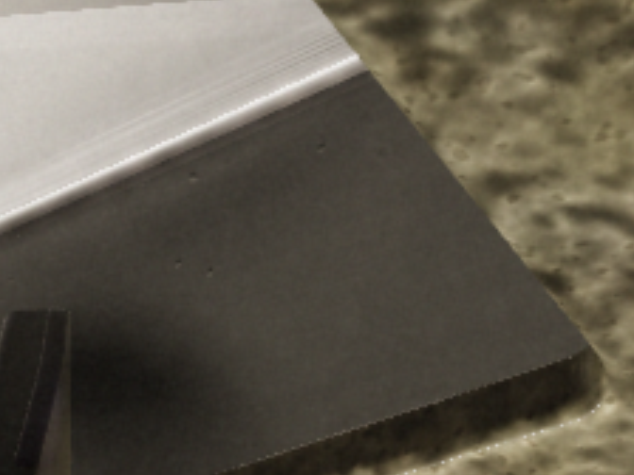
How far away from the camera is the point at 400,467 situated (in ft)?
1.203

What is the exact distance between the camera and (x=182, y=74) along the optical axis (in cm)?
48.1

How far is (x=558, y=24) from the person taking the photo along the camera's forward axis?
0.262m

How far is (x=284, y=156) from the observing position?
0.468 metres

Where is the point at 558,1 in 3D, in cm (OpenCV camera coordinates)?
(4.1, -4.0, 25.8)

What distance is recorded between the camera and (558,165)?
287mm

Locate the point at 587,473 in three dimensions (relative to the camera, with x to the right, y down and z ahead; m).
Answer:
(0.064, 0.056, 0.362)

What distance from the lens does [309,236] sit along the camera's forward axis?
44.0 cm

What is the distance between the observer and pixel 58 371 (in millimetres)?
136

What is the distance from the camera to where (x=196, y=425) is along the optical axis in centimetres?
41.9

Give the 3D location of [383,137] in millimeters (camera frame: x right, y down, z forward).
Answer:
(20, -30, 447)

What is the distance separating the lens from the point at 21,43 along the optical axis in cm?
47.8
